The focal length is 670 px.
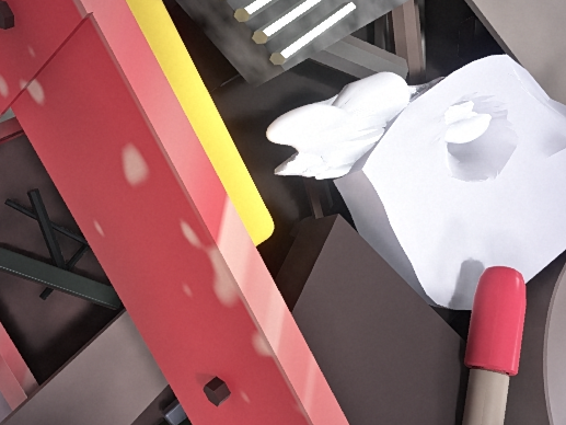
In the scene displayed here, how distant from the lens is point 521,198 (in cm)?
22.4

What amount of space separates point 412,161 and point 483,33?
0.12 metres

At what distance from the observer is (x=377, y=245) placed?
19.9 centimetres

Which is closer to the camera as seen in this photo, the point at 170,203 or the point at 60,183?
the point at 170,203

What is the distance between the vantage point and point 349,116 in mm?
184

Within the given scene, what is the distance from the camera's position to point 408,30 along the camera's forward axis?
0.832 ft

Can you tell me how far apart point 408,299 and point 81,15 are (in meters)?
0.11

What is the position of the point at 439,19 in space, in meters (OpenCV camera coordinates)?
(0.071, -0.088, 0.304)

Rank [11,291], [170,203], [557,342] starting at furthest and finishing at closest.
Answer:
[11,291] > [557,342] > [170,203]

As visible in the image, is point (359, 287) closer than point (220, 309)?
No

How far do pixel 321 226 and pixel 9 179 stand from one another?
0.34 metres

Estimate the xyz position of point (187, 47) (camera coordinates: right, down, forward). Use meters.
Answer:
(-0.029, -0.051, 0.209)

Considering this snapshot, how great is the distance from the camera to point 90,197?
0.18 m

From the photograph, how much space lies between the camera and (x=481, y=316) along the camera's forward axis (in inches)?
7.69

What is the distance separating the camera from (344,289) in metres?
0.18

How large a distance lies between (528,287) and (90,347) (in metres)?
0.26

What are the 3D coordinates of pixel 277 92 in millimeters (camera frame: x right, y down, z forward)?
(-2, -44, 245)

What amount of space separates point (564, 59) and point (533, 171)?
67 mm

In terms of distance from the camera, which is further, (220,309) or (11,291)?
(11,291)

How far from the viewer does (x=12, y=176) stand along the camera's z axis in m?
0.47

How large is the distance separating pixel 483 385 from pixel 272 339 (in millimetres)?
73

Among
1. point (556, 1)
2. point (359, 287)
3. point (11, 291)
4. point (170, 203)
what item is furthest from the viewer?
point (11, 291)

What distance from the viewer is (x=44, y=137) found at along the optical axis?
0.19 metres
